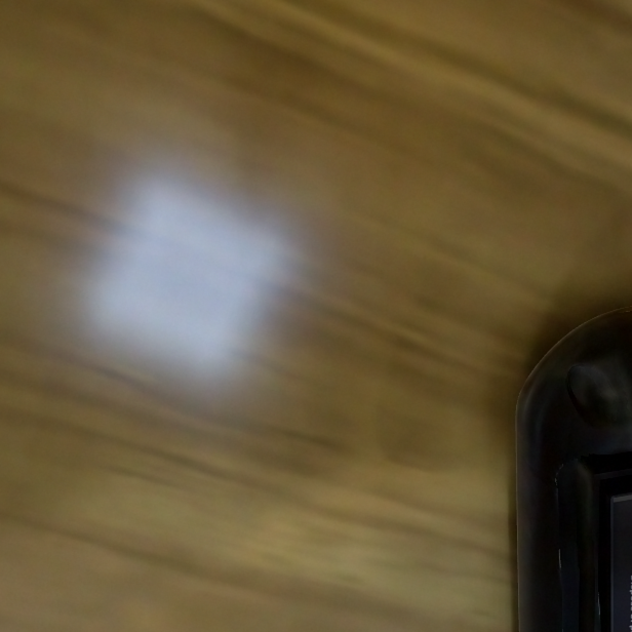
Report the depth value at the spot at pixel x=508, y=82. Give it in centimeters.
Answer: 12.2 cm
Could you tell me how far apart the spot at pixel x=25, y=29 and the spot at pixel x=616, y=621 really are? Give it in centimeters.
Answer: 13.1 cm
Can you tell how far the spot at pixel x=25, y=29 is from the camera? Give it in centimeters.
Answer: 11.3 cm
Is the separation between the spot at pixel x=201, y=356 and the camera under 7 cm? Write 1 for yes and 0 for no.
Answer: 0
